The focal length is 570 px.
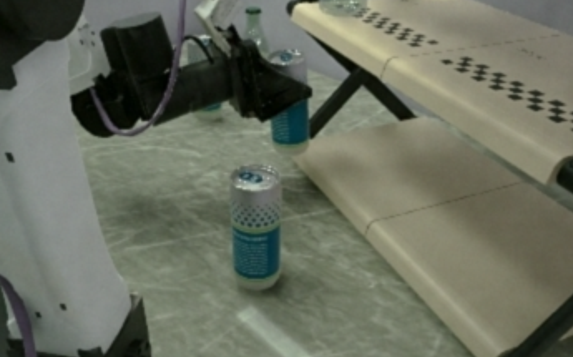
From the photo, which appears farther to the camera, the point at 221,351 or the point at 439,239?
the point at 439,239

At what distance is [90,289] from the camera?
0.333 m

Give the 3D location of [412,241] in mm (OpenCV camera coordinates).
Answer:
(148, 75, 662)

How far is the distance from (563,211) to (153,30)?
544 mm

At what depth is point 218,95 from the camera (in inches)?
27.41

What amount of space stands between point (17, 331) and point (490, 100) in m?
0.413

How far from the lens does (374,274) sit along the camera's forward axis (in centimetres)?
65.1

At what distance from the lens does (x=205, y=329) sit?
22.50 inches

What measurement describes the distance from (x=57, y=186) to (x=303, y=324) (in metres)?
0.352

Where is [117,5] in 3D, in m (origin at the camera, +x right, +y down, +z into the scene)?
(-0.366, -0.370, 1.250)

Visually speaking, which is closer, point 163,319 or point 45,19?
point 45,19

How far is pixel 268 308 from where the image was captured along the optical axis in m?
0.601

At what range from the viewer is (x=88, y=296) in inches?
13.06

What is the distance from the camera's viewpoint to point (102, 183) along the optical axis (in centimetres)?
81.2

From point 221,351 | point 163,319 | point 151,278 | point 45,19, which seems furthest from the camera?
point 151,278

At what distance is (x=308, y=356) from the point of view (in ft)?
1.785

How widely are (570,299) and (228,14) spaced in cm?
45.6
